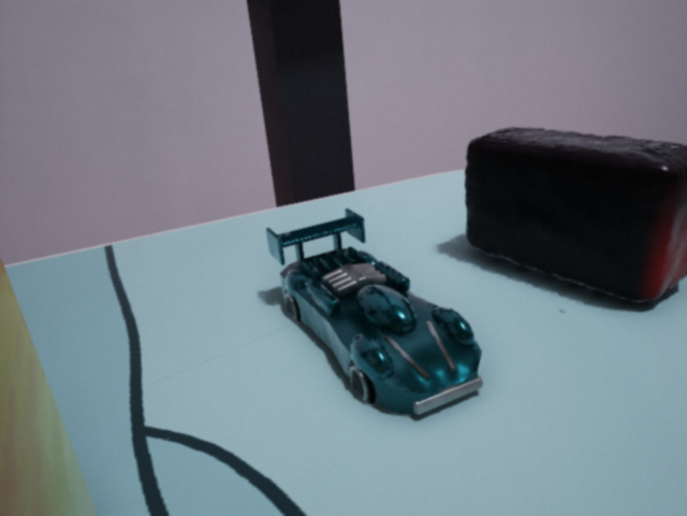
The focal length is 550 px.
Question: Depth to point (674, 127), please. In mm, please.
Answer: 1086

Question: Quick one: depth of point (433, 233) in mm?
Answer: 206

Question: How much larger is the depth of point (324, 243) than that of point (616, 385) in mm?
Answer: 88

